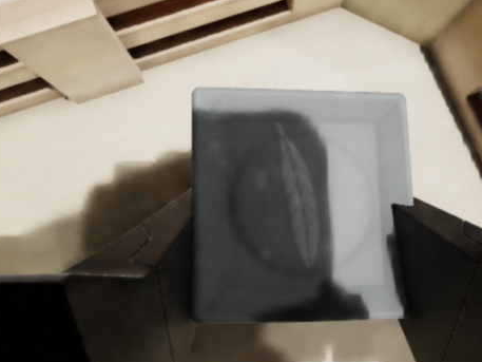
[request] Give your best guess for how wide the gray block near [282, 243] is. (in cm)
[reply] 5.3
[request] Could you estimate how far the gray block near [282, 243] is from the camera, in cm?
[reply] 8.2
